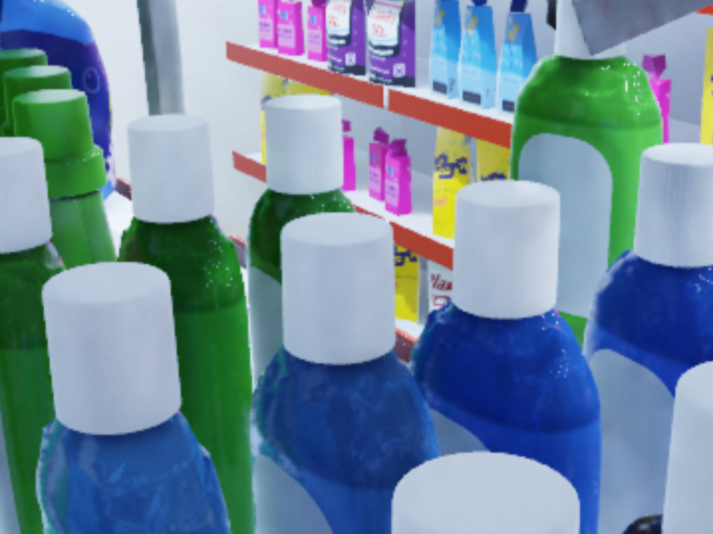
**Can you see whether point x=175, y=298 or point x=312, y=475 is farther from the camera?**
point x=175, y=298

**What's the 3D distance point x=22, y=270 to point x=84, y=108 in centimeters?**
~17.5 centimetres

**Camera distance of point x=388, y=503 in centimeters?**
~32.1 centimetres

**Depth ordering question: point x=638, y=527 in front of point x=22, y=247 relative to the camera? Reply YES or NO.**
YES

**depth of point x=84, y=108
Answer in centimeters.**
~57.9 centimetres

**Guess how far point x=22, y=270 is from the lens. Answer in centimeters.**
~42.1 centimetres

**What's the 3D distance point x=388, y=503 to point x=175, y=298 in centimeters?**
~15.1 centimetres

